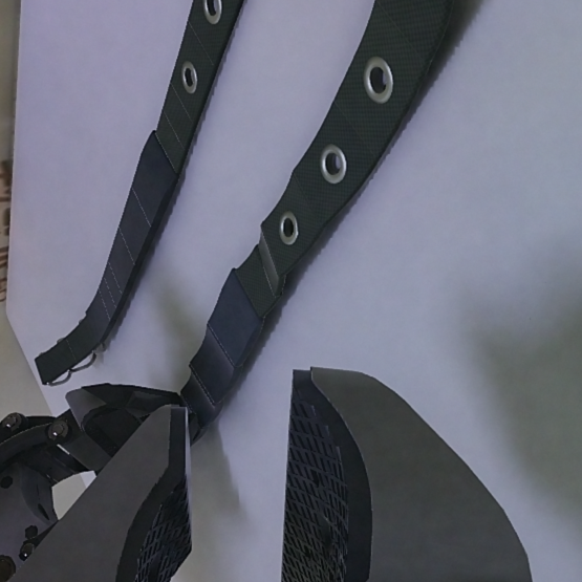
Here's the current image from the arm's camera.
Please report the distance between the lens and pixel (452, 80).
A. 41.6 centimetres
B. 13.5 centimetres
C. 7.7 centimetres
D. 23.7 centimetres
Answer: B. 13.5 centimetres
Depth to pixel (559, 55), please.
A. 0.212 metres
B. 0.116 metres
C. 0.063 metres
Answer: B. 0.116 metres
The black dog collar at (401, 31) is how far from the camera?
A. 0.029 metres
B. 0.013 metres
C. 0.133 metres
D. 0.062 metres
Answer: C. 0.133 metres
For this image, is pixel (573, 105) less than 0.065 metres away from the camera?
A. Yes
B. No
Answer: B. No
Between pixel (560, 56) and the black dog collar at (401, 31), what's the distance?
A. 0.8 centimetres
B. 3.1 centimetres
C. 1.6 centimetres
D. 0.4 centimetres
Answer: B. 3.1 centimetres
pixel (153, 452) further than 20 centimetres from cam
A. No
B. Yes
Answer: A. No
